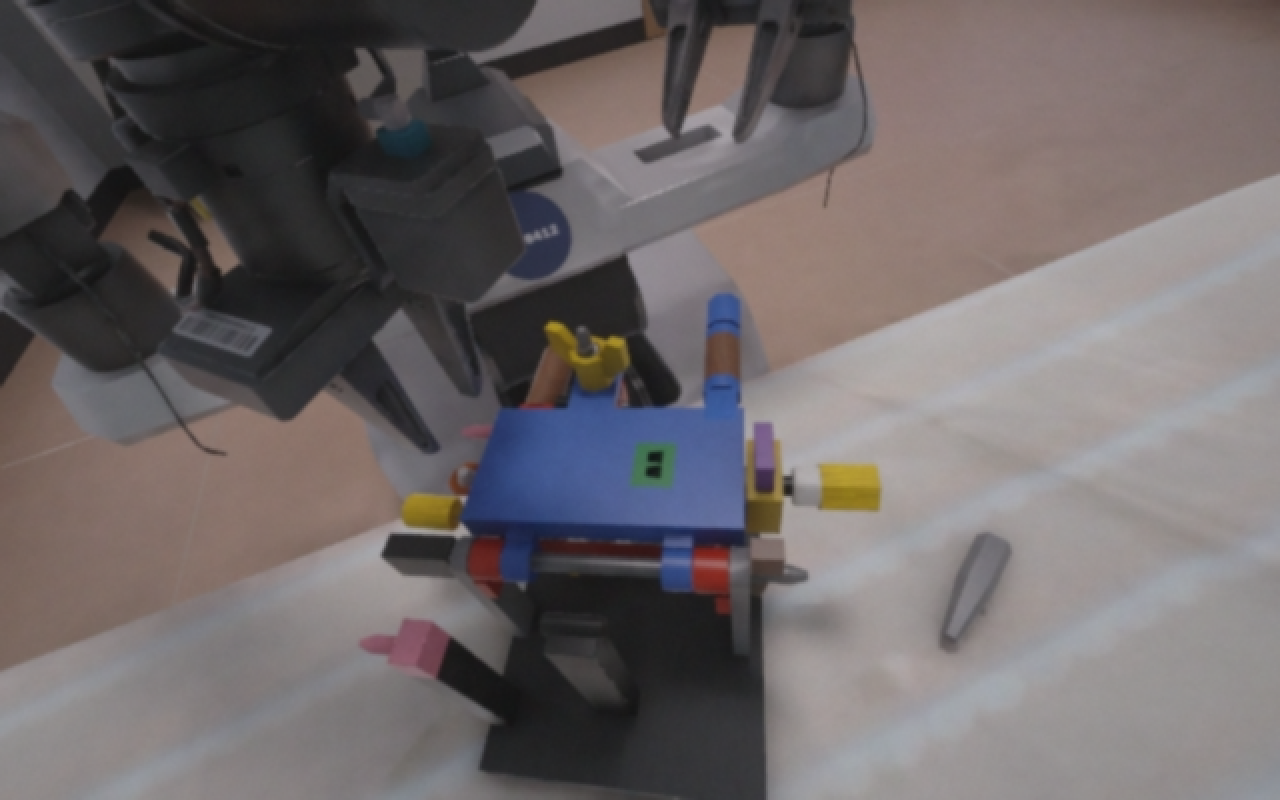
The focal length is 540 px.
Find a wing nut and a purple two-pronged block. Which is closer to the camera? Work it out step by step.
Wing nut: at (595, 369), depth ≈ 27.0 cm
Purple two-pronged block: at (763, 443), depth ≈ 22.6 cm
Depths: 22.6 < 27.0
Closer: purple two-pronged block
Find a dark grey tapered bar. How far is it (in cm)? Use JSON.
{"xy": [985, 553], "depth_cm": 29.5}
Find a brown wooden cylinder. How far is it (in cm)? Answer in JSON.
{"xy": [729, 375], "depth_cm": 27.4}
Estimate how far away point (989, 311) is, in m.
0.435
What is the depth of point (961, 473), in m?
0.346
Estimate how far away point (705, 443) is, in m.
0.250
